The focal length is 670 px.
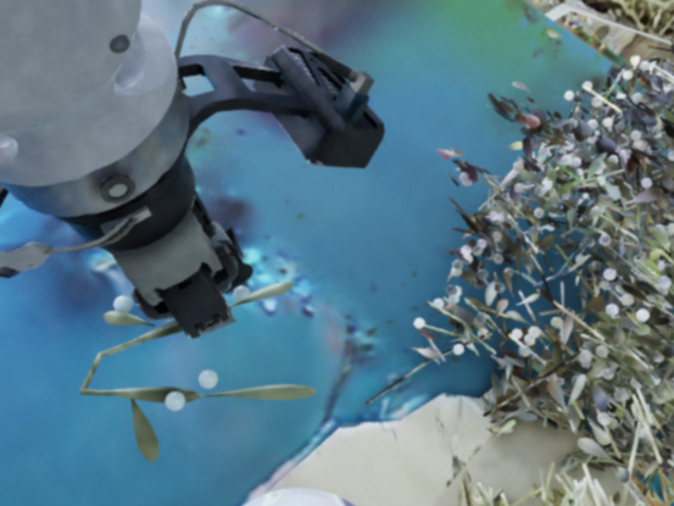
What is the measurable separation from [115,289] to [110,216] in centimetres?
27.9

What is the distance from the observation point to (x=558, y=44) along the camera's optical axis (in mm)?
1020

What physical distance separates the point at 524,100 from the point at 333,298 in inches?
18.34

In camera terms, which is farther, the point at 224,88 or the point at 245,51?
the point at 245,51

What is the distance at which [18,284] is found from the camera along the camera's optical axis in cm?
49.4

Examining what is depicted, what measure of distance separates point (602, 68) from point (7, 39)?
100.4cm

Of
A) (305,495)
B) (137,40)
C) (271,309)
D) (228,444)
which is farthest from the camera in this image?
(271,309)

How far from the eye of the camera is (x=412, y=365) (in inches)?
21.72

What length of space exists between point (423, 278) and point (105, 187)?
1.391 ft

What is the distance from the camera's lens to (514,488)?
496mm

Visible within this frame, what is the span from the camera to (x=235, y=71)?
30.5cm

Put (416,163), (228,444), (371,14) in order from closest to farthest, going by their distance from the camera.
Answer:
(228,444) < (416,163) < (371,14)

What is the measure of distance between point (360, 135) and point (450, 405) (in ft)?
0.945

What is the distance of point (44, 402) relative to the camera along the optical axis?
44.4 cm

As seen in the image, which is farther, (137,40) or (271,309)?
(271,309)

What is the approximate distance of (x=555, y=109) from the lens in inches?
35.10

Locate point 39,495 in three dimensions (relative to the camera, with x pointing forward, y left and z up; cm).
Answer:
(40.7, 18.1, -14.8)

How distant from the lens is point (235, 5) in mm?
284

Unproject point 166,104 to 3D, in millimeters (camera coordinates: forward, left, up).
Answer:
(229, 58, 51)

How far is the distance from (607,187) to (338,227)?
24.5 centimetres

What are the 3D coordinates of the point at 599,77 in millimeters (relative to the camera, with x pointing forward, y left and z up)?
(990, -391, 261)

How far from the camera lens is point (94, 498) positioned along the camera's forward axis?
1.363 feet

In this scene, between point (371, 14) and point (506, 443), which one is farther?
point (371, 14)
